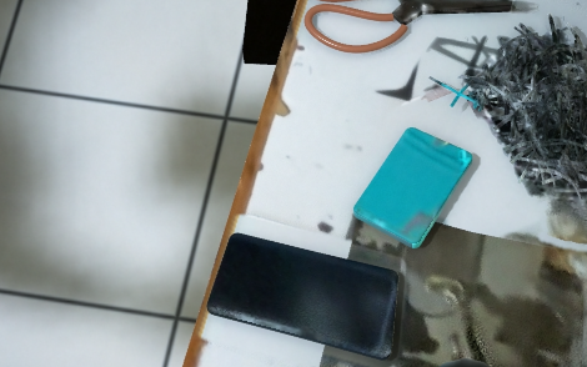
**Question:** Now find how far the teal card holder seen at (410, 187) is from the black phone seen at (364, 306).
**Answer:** ~0.4 ft

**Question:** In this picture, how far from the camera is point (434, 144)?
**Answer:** ~6.9 ft

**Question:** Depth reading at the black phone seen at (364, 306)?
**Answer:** ~6.6 ft

